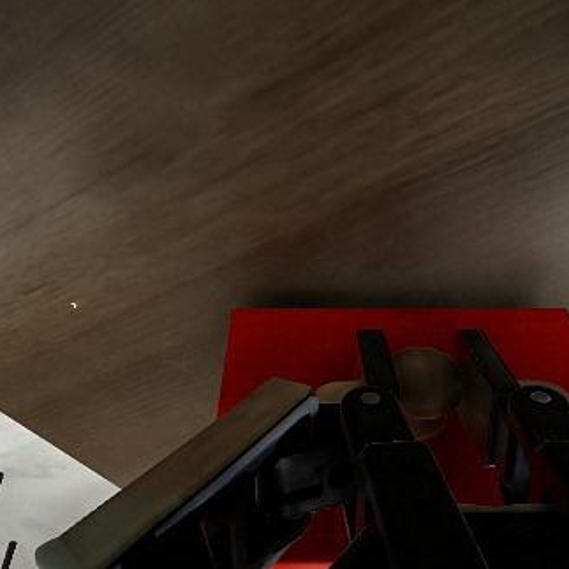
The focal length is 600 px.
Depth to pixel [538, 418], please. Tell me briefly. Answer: Roughly 11.4 cm from the viewpoint.
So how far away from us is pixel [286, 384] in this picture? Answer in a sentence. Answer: It's roughly 12.1 cm from the lens.
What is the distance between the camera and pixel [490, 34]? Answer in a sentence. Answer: That's 15.7 cm.
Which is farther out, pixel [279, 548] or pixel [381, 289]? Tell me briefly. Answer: Pixel [381, 289], by depth.
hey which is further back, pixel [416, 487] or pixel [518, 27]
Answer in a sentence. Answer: I think pixel [518, 27].
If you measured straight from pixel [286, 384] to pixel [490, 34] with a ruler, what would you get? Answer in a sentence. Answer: I get 10.6 cm.
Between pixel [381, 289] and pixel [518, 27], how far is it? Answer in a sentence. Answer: It's about 9.4 cm.
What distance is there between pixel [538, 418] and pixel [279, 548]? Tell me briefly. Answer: Looks like 5.7 cm.
